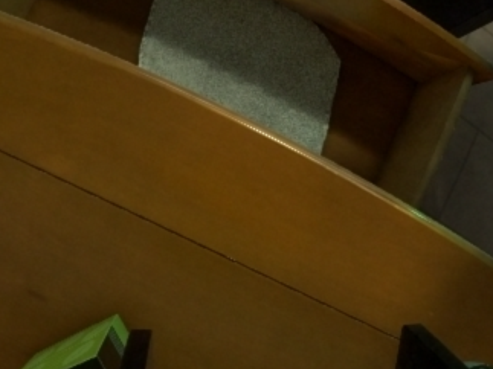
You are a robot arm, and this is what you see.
[request] What is the distance that the fingertips are from the surface at column 67, row 237 in cm? Format: JSON
[reply] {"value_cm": 18.1}
[request] sideways + vertical offset from gripper axis to the surface at column 107, row 200
(Unit: cm) Format: JSON Positive means right and up.
[reply] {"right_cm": -8.4, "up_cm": 2.8}
[request] Find the depth of the surface at column 312, row 333. (Unit: cm) Format: JSON
[reply] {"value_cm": 31.8}
[request] Looking down from my wrist, is the surface at column 312, row 333 off to my left? Format: JSON
[reply] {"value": false}
[request] Along the line the hand is pointing, how far ahead of the fingertips does the surface at column 107, row 200 lie in cm? Format: JSON
[reply] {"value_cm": 14.6}
